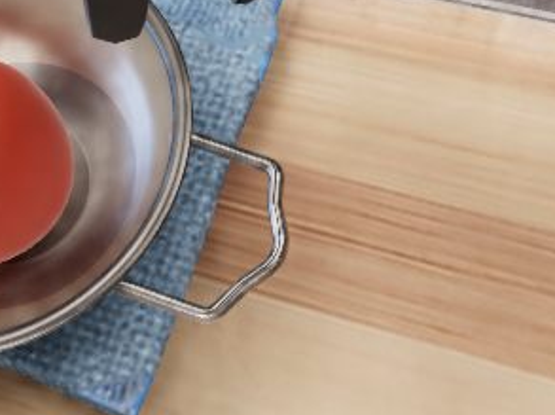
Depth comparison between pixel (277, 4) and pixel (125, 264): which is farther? Pixel (277, 4)
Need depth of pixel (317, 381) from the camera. 296mm
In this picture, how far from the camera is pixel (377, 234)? 307mm
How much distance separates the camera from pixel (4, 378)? 309mm
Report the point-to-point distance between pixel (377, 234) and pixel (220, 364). 44mm
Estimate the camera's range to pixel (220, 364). 301mm
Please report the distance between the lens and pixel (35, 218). 286mm
